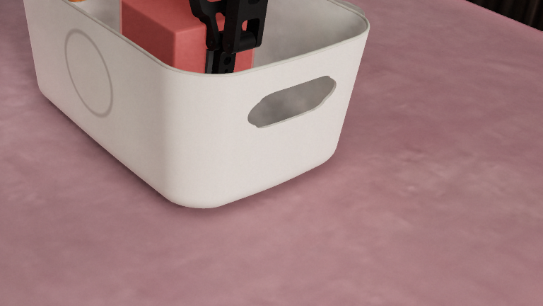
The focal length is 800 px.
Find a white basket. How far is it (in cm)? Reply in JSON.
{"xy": [283, 127], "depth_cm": 51.2}
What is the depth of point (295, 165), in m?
0.55
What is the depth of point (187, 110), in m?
0.47
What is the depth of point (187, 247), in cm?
49.1
